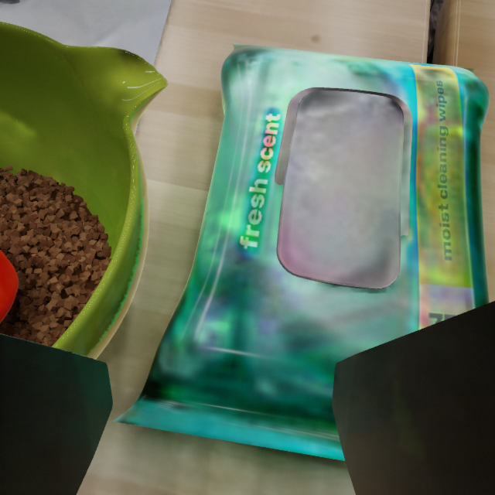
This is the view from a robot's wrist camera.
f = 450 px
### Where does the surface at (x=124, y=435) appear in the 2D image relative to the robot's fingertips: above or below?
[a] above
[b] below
[b] below

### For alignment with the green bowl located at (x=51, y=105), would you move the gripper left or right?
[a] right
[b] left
[b] left

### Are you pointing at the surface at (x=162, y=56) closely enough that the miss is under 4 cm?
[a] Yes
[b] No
[b] No

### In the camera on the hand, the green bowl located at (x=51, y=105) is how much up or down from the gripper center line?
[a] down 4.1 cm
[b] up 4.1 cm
[b] up 4.1 cm

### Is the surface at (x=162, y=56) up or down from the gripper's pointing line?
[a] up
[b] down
[a] up

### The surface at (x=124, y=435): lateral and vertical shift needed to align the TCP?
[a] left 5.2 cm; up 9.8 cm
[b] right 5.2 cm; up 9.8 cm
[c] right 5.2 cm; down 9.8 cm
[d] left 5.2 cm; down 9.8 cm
[d] left 5.2 cm; down 9.8 cm

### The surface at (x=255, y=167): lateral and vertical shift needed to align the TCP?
Right 0.9 cm; up 1.5 cm.

